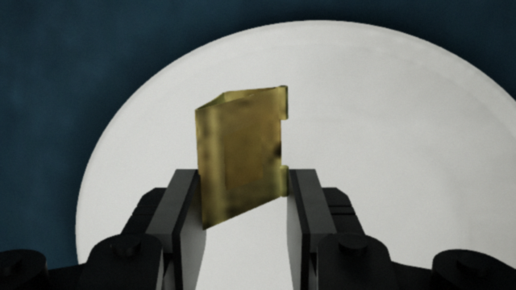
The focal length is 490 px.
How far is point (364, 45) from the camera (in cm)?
17.7
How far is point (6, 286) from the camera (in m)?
0.07
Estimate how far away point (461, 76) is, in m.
0.18
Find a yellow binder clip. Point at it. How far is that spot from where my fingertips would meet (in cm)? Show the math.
Where the fingertips would meet: at (245, 214), depth ≈ 12.4 cm
Yellow binder clip: at (238, 159), depth ≈ 11.8 cm
Ahead = object depth − fingertip depth = 11.8 − 12.4 = -0.6 cm
Right of the fingertips ≈ -0.2 cm
Down from the fingertips ≈ -1.4 cm
Straight-line distance = √(ahead² + right² + down²) = √((-0.6)² + (-0.2)² + (-1.4)²) = 1.5 cm
